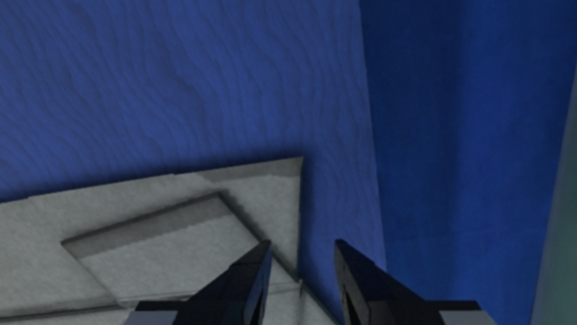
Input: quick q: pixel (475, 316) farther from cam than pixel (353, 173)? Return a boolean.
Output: false
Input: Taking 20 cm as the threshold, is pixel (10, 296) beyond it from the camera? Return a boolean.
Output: true
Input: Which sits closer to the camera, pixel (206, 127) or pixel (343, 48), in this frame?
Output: pixel (343, 48)
